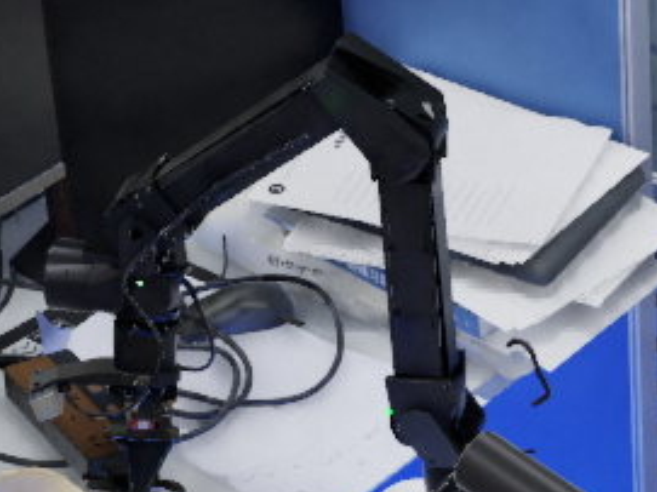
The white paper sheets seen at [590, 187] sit 4.24 m from the camera.
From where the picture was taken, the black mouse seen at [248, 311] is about 4.25 m away.
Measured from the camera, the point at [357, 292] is 4.29 m away.
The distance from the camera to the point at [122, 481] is 3.98 m.
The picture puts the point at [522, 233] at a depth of 4.17 m.
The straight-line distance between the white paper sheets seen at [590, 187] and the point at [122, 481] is 0.56 m.
